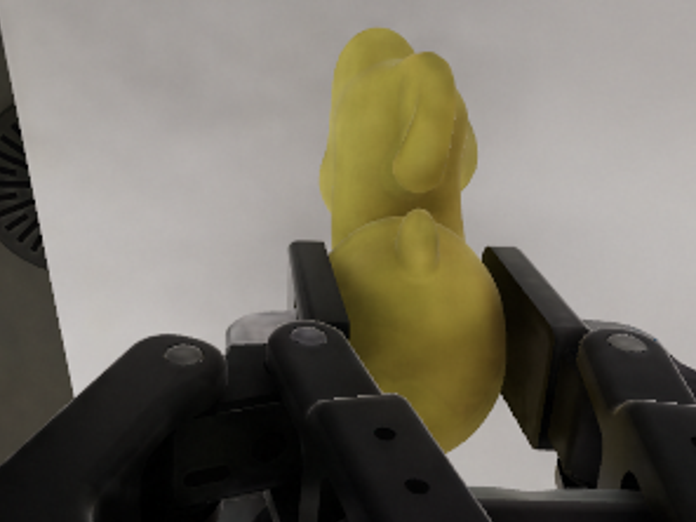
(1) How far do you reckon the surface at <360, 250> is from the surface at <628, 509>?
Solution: Approx. 6.8 cm
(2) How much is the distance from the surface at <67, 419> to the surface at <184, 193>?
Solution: Approx. 18.4 cm
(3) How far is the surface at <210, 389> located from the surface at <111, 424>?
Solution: Approx. 1.6 cm
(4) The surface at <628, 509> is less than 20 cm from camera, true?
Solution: Yes
